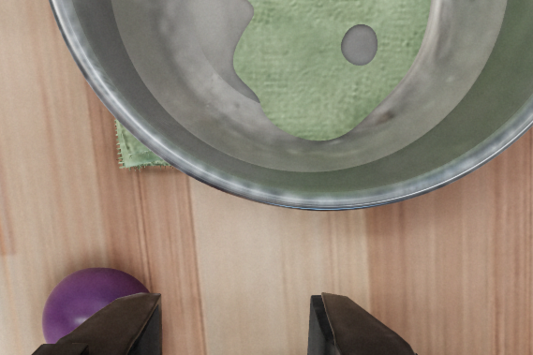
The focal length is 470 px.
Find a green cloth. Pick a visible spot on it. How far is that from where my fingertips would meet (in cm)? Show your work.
Where the fingertips would meet: at (234, 331), depth ≈ 12.8 cm
Green cloth: at (293, 91), depth ≈ 14.6 cm
Forward = object depth − fingertip depth = 14.6 − 12.8 = 1.8 cm
Right of the fingertips ≈ 1.8 cm
Down from the fingertips ≈ -7.0 cm
Total distance = √(forward² + right² + down²) = √(1.8² + 1.8² + (-7.0)²) = 7.4 cm
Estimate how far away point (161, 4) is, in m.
0.14
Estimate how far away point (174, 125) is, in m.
0.12
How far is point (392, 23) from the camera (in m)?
0.14
